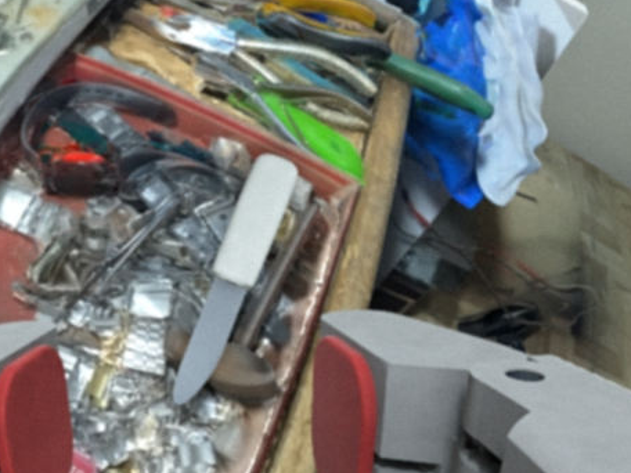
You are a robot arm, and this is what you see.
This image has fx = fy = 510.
Q1. In this picture, how far from the camera is the blue plastic bag near (442, 43)? In cm, please. Just the number.
A1. 44

Q2. What distance is the point at (235, 224) from the camera at? In cm, please. Just the number.
A2. 26

Q3. What's the extra depth of the point at (86, 447) beyond the point at (332, 401)? In cm, please. Just the number.
A3. 11

Q4. Would the point at (500, 346) be farther from the viewpoint than the point at (134, 73)?
A4. no

Q5. Roughly how far is the blue plastic bag near (442, 43) from the white handled knife near (264, 177) in the actual scene? In cm, please. Just the number.
A5. 26

Q6. How far is the point at (241, 151) from where the picture was taken? In cm, please. Just the number.
A6. 30

Q7. I want to know how far the point at (86, 447) is from the point at (235, 224). In cm, please. Just the number.
A7. 13

